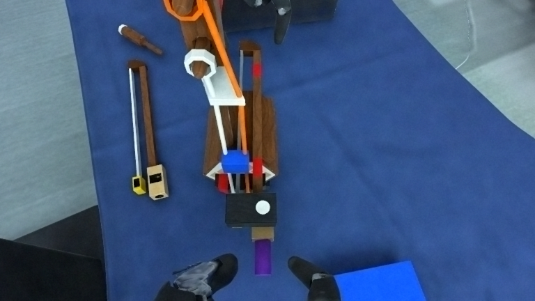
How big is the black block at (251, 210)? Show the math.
Physical span ≈ 4.0 cm
Endpoints: (225, 210), (277, 210)
Span in the image = 277 - 225 = 52 px
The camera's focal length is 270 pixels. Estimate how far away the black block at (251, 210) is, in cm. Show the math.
Depth = focal length × physical span / span in the image = 270 × 4.0 / 52 = 20.8 cm
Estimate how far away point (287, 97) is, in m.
0.411
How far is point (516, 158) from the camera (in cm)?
37.4
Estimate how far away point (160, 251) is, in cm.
30.5
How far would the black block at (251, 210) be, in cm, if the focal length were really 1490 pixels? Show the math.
Depth = focal length × physical span / span in the image = 1490 × 4.0 / 52 = 114.6 cm
